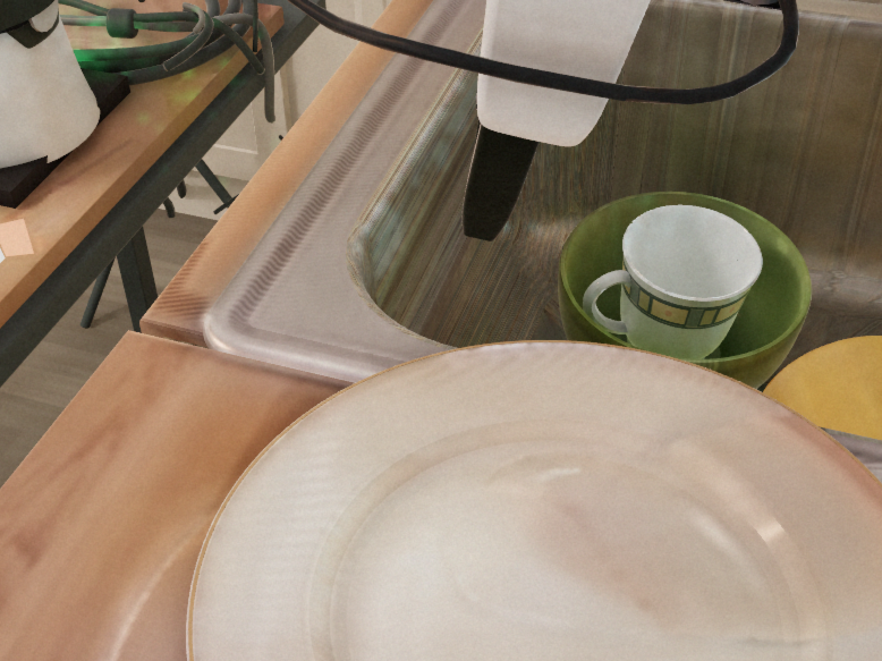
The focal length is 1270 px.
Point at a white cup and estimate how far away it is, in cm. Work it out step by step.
Position in the image: (693, 271)
Opposite edges: (622, 249), (737, 312)
Apparent size = √((737 − 622)² + (312 − 249)²) = 131 px
Actual size ≈ 8.1 cm
Depth = focal length × actual size / apparent size = 1270 × 8.1 / 131 = 78.5 cm
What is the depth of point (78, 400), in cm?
56.4
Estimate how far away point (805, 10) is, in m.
0.796
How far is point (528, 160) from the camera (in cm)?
47.4
